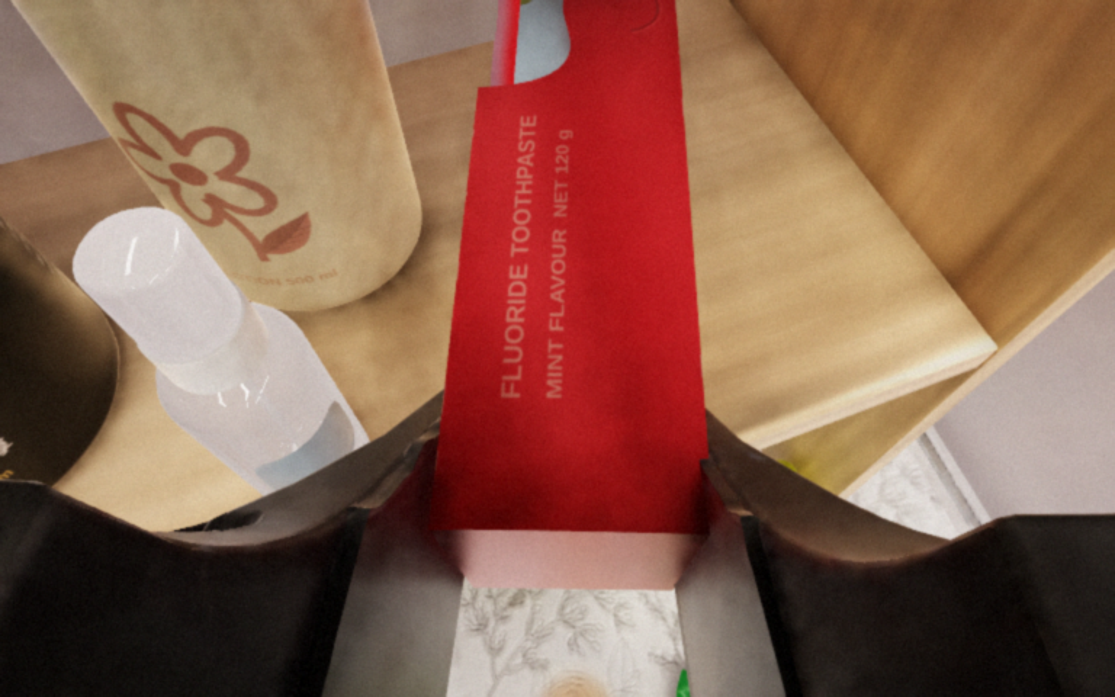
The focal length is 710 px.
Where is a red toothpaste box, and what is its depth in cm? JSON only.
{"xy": [620, 498], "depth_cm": 9.9}
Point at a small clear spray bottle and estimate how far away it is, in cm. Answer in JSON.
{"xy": [263, 410], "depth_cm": 14.6}
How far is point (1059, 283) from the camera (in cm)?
19.9
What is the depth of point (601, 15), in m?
0.146
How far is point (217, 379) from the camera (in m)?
0.138
